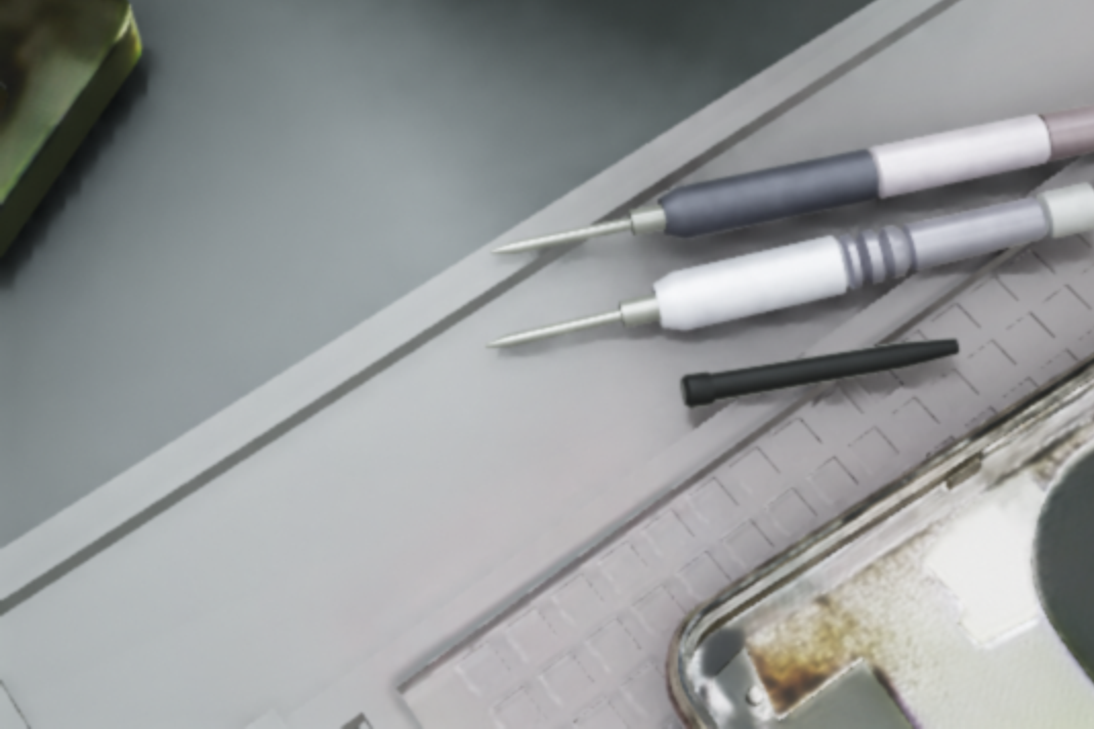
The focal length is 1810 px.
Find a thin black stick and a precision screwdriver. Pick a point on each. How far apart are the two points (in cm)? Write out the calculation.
Thin black stick: at (707, 386), depth ≈ 23.6 cm
Precision screwdriver: at (722, 197), depth ≈ 25.0 cm
Difference in the image plane ≈ 2.5 cm
Depth difference = 25.0 - 23.6 = 1.4 cm
Straight-line distance = √(difference in the image plane² + depth difference²) = √(2.5² + 1.4²) = 2.9 cm
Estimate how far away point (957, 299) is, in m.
0.255
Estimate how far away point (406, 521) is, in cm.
23.5
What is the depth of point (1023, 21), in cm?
28.2
